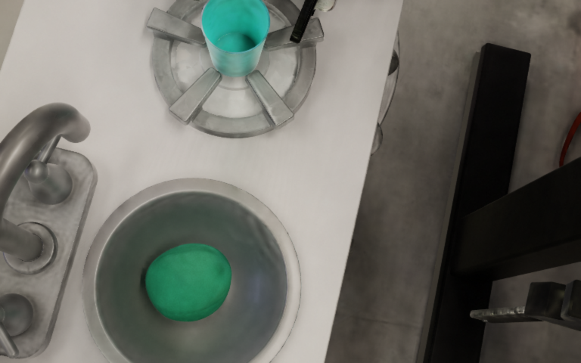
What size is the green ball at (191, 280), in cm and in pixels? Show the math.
Real span ≈ 6.8 cm
Endpoints: (151, 301), (229, 262)
Apparent span = √((229 - 151)² + (301 - 262)²) = 87 px
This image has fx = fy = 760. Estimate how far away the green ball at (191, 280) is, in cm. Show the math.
Distance = focal length · real span / apparent span = 760 · 6.8 / 87 = 59.4 cm
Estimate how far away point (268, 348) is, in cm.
56.9
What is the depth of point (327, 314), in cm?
58.1
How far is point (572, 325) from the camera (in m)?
0.40
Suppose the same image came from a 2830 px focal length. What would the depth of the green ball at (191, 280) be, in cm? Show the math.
Distance = focal length · real span / apparent span = 2830 · 6.8 / 87 = 221.2 cm
